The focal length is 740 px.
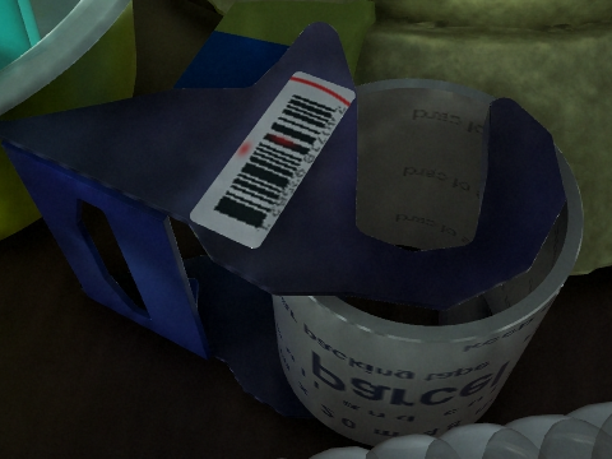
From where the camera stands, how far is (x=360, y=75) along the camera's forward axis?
0.551 feet

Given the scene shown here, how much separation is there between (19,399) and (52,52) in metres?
0.07

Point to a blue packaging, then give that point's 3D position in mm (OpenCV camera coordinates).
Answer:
[467, 172], at (31, -11, 142)

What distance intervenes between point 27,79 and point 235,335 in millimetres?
68

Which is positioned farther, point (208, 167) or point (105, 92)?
point (105, 92)

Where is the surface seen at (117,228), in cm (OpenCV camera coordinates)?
(-3.1, 0.0, 12.4)

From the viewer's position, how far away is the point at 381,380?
0.12 m

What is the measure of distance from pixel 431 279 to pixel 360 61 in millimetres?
77

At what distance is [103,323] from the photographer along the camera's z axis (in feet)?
0.54

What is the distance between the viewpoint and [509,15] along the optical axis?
164 millimetres

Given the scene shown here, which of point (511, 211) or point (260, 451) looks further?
point (260, 451)

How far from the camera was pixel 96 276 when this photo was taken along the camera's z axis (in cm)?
15.1

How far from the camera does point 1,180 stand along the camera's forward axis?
0.15m

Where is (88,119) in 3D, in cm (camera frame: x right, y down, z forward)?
(-3.6, -1.8, 12.2)

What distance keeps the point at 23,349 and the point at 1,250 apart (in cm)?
2.7

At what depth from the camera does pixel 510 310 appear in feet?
0.34

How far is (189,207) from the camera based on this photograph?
4.43 inches
